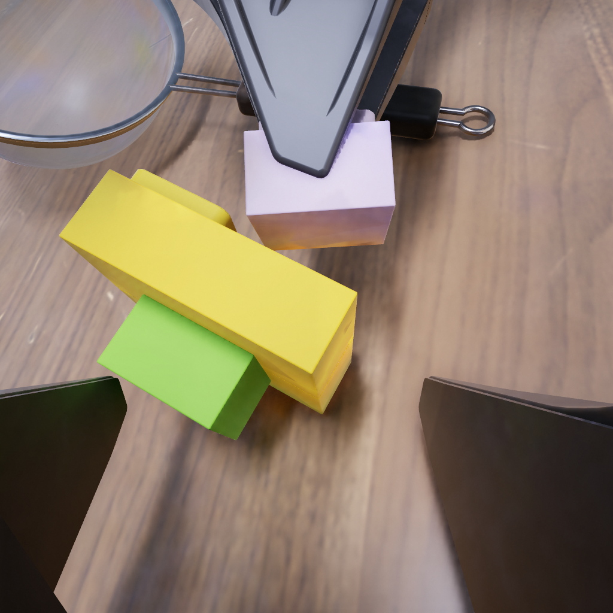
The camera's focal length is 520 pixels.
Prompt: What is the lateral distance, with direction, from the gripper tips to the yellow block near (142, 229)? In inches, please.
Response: Just about 1.1 in to the left.

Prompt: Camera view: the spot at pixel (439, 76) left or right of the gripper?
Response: For the spot at pixel (439, 76), it's right.

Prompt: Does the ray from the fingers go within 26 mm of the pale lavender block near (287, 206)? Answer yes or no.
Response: no

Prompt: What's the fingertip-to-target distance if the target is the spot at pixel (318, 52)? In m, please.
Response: approx 0.079 m

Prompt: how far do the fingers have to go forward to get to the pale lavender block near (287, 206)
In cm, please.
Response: Around 1.0 cm to go.

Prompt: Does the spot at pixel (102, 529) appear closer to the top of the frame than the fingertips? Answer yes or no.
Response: No.

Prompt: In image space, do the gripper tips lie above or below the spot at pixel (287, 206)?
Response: The gripper tips appear below the spot at pixel (287, 206) in the image.

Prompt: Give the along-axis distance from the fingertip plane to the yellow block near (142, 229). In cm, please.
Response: Around 0.9 cm to go.

